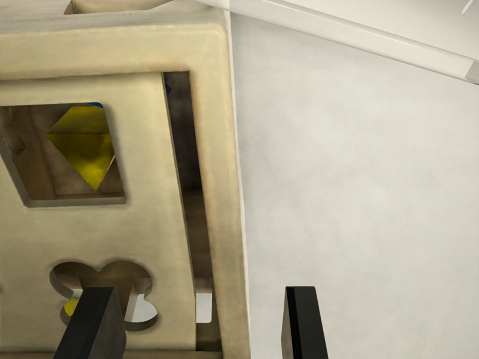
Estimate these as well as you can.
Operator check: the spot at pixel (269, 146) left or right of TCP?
That's right.
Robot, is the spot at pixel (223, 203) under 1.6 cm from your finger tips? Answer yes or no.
no
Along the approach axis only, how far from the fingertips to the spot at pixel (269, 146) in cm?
About 16.6 cm.
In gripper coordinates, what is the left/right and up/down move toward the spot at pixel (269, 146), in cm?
Aligning the claw with the spot at pixel (269, 146) in gripper coordinates takes 2.9 cm to the right and 3.5 cm down.
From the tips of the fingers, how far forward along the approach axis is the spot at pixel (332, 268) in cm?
16.6 cm ahead.
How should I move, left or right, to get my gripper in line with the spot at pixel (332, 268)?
Right, I think.
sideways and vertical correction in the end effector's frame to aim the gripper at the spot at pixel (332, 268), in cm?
Shift 8.2 cm to the right and 14.0 cm down.
